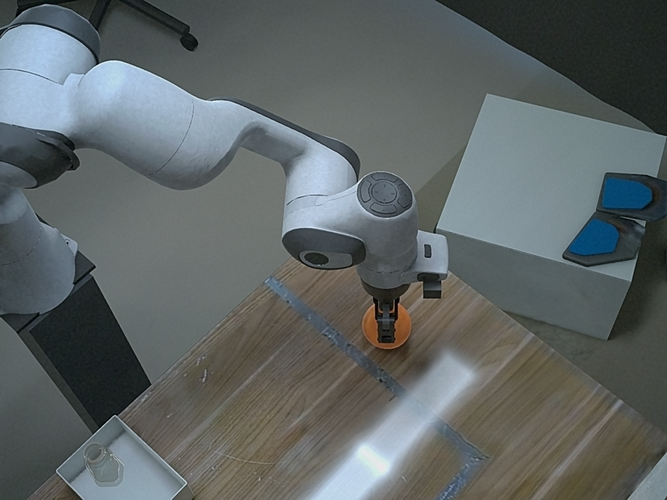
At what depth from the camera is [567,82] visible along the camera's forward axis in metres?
2.93

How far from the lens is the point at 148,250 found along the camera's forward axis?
269.1cm

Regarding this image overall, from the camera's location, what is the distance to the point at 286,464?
143.5 centimetres

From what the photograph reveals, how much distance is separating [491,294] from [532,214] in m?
0.27

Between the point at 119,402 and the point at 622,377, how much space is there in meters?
1.26

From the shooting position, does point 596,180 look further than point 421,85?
No

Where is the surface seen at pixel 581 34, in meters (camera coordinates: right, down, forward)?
(0.720, -0.625, 2.753)

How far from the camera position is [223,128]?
111.1 cm

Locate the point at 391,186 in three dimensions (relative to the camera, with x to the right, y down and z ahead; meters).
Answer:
(0.073, -0.081, 1.197)

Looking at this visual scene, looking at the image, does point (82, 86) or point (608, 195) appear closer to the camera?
point (82, 86)

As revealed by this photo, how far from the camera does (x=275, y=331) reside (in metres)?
1.55

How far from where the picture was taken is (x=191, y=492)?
1.40m

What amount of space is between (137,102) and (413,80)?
6.641 feet

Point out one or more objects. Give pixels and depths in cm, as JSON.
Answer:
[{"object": "white box", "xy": [574, 249], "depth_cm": 222.5}, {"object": "clear glass bottle", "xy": [94, 458], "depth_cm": 141.8}]

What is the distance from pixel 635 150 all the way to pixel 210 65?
137.2 cm

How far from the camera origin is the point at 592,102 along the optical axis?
9.450ft

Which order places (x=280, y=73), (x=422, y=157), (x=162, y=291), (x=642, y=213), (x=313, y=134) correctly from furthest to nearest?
(x=280, y=73), (x=422, y=157), (x=162, y=291), (x=642, y=213), (x=313, y=134)

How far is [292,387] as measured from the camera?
1.50 meters
